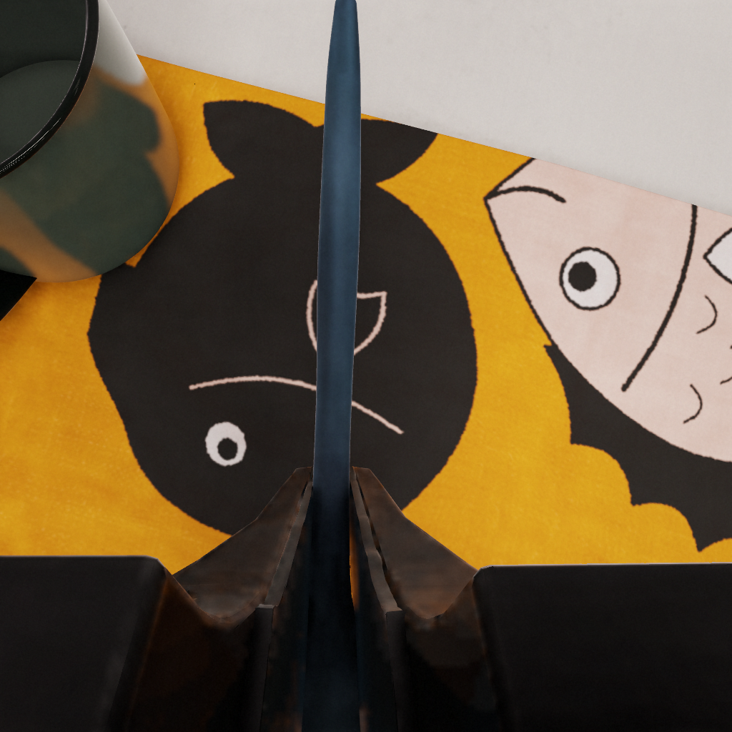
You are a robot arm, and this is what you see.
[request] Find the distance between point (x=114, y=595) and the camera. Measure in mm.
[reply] 34 mm
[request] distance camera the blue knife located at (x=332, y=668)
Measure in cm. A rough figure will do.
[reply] 13 cm
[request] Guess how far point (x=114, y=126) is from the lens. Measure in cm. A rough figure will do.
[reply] 17 cm
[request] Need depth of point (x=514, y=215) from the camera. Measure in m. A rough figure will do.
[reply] 0.24 m
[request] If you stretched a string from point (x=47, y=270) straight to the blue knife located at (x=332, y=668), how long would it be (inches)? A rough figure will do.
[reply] 6 in
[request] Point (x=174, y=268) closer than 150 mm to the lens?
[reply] no
